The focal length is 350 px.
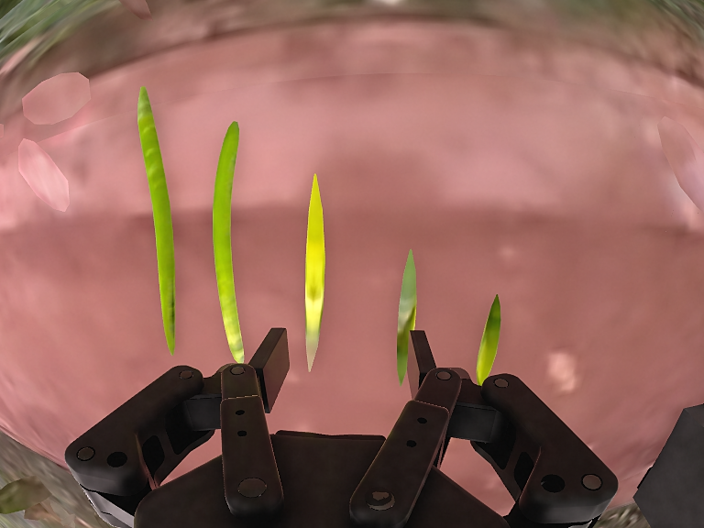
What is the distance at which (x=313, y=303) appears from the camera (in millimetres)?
218

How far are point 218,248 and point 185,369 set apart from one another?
0.118 meters

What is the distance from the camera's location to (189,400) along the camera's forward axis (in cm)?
10.3

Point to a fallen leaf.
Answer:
[682,148]

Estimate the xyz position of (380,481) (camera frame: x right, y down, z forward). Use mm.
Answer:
(6, 44, 62)

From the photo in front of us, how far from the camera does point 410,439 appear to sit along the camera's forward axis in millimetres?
74

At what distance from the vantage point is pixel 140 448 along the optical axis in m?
0.077

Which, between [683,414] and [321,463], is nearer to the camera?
[321,463]

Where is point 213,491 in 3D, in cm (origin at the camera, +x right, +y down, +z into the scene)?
(-3.1, 5.1, 6.3)

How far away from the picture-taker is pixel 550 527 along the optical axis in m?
0.055

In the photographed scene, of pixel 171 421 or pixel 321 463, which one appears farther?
pixel 171 421

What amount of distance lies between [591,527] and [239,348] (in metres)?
0.226

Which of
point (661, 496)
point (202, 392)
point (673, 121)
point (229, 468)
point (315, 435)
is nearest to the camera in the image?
point (229, 468)

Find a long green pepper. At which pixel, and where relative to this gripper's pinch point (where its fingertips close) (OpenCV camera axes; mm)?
(155, 173), offset (-130, -98, 45)

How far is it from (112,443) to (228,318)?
158 millimetres

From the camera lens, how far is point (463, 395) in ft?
0.347

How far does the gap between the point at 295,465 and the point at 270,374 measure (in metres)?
0.059

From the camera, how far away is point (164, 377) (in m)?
0.102

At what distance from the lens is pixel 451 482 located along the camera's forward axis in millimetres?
68
